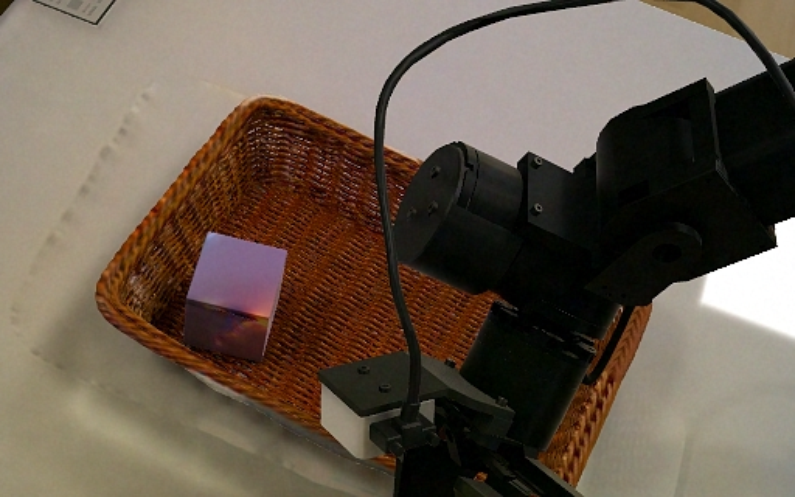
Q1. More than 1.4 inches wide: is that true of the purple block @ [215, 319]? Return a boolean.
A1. True

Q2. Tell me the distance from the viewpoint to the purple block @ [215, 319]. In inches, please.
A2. By my estimate, the purple block @ [215, 319] is 36.0 inches from the camera.

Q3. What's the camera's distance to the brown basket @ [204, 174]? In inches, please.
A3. The camera depth at the brown basket @ [204, 174] is 38.3 inches.

